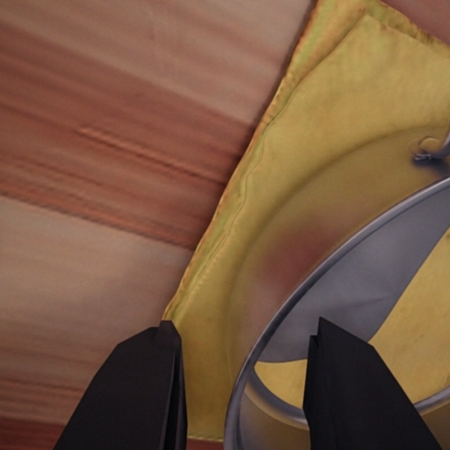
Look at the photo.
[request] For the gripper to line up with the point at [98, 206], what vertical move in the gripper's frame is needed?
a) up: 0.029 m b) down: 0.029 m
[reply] a
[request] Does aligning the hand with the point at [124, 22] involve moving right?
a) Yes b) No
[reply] b
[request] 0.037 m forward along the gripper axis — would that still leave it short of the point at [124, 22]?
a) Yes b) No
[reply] b
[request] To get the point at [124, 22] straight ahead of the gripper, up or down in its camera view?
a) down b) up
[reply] b
